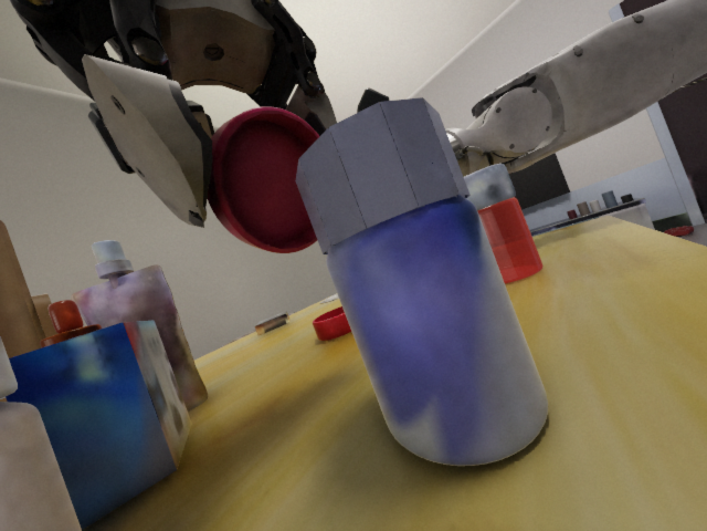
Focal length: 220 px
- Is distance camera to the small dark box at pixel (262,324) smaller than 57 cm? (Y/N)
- Y.
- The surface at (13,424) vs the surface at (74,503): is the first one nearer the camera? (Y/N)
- Y.
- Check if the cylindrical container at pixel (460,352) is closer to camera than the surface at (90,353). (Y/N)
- Y.
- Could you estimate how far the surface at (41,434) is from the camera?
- 6.0 cm.
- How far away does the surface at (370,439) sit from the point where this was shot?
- 7.7 cm.
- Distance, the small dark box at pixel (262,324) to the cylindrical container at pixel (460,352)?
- 43.1 cm.
